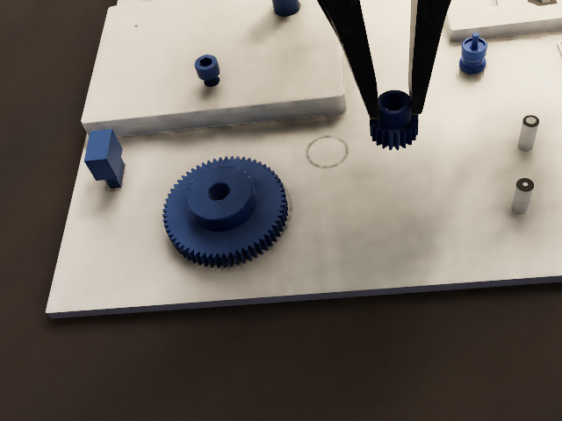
I want to know how far the small blue bolt at (210, 70) is from the camera.

14.2 inches

Is the small blue gear at (389, 122) further away from the camera than the small blue peg at (471, 60)?

no

How far is it from the small blue bolt at (210, 70) over to the small blue peg at (471, 60)?

5.7 inches

Of the two, the spot at pixel (132, 205) and the spot at pixel (539, 343), which is closest to the camera?

the spot at pixel (539, 343)

How far away does the spot at pixel (205, 25) sit from the point where this was shot?

16.0 inches

